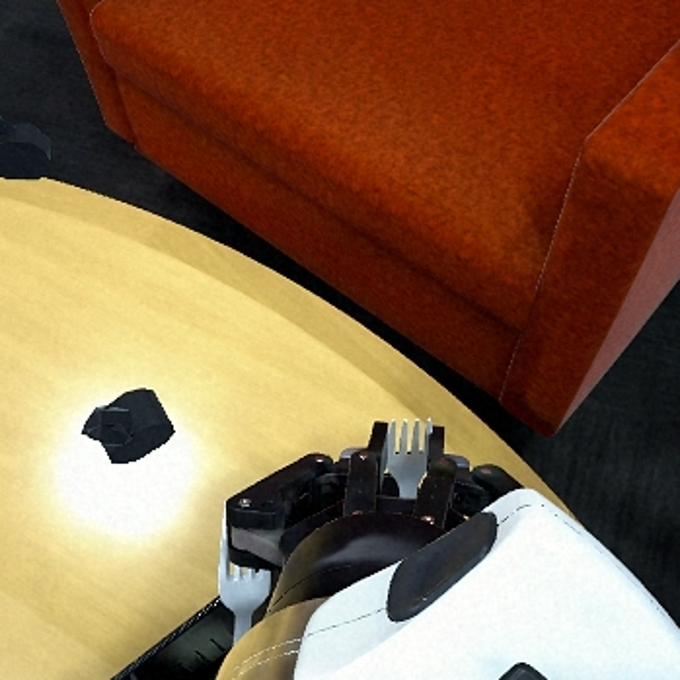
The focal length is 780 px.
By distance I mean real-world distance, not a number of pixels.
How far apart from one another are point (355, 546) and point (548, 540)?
0.271 feet

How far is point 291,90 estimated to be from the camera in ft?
2.98

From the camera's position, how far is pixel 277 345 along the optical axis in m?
0.59

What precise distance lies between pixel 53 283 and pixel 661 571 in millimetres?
838

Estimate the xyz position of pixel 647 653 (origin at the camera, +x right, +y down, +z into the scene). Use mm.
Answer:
(68, 69, 170)

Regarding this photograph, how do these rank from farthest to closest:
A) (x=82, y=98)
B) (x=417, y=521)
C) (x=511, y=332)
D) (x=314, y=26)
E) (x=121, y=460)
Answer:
(x=82, y=98)
(x=314, y=26)
(x=511, y=332)
(x=417, y=521)
(x=121, y=460)

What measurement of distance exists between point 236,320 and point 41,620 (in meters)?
0.25

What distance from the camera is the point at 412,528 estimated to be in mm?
246

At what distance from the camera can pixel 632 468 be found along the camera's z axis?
1098mm

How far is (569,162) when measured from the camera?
82.4cm

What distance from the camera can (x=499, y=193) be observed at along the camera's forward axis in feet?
2.66

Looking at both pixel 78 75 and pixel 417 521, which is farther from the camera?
pixel 78 75

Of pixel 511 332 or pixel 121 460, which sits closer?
pixel 121 460

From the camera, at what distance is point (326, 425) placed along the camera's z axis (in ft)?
1.82

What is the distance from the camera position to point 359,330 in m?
0.59

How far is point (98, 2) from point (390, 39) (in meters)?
0.40

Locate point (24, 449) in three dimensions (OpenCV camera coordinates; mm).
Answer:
(-225, 78, 558)

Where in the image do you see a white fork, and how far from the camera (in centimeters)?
(410, 466), 39.9 centimeters
